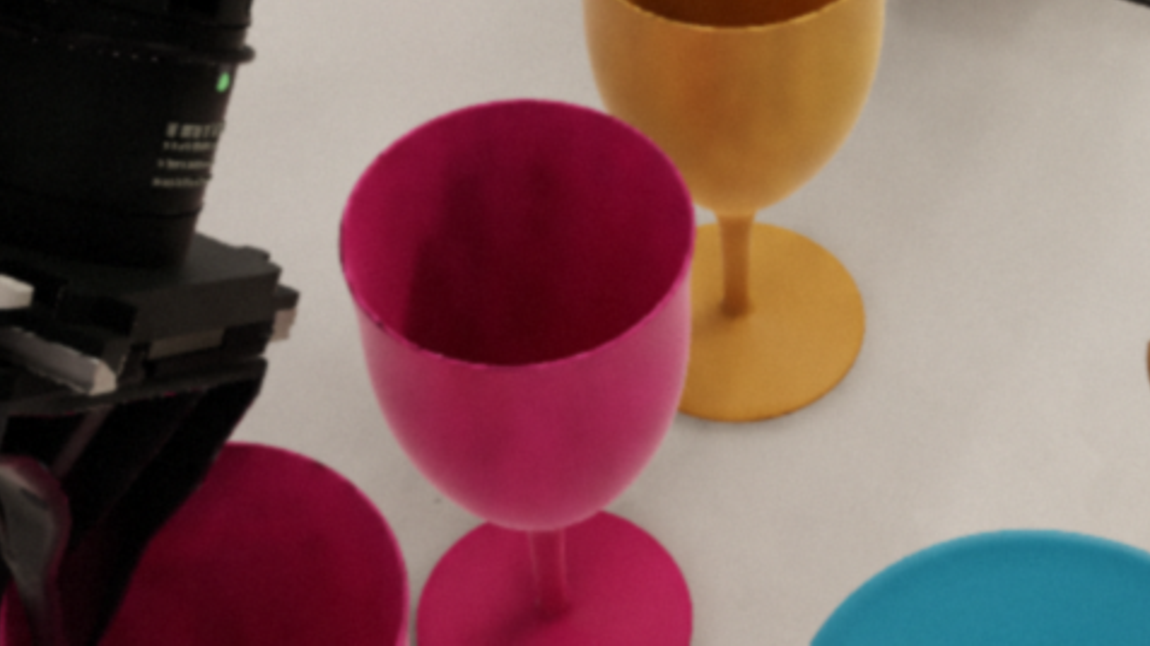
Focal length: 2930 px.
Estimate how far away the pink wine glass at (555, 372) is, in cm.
69.8
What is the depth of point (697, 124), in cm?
75.1
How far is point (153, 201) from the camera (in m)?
0.54
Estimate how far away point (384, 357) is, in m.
0.68
